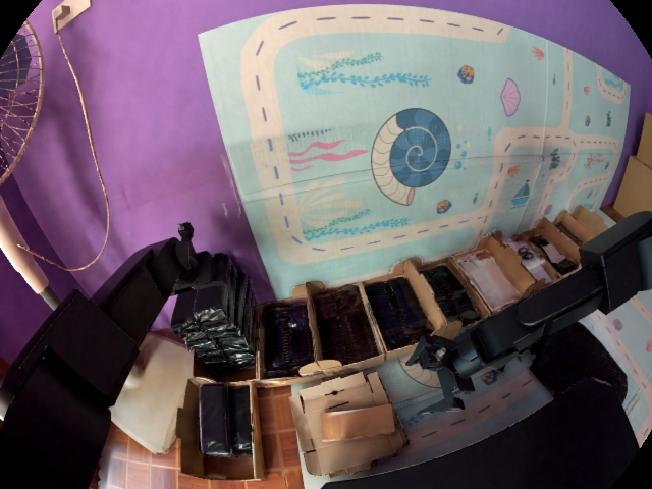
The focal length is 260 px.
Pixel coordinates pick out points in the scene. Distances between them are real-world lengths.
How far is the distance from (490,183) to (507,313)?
0.481 m

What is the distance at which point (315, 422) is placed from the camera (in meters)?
0.499

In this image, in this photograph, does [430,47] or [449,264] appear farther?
[449,264]

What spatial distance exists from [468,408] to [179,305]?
2.489 ft

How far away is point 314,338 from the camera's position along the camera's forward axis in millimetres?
604

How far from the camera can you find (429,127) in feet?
1.712

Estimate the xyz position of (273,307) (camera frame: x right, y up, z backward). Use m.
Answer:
(-0.168, -0.200, -0.798)

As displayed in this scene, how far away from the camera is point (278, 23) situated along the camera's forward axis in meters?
0.353

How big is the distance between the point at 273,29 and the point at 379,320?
755 mm

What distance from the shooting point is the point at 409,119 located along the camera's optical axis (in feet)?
1.657

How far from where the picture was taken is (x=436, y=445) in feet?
1.400

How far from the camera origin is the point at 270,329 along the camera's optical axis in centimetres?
72.9

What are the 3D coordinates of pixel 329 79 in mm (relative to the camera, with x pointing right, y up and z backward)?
(7, 321, -434)

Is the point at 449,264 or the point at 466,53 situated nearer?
the point at 466,53

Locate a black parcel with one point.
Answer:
(242, 416)

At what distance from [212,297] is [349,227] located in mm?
372

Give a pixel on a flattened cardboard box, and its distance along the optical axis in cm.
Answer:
(352,393), 54.2 cm

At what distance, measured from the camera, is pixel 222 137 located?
47.0cm

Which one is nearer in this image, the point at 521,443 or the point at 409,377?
the point at 521,443
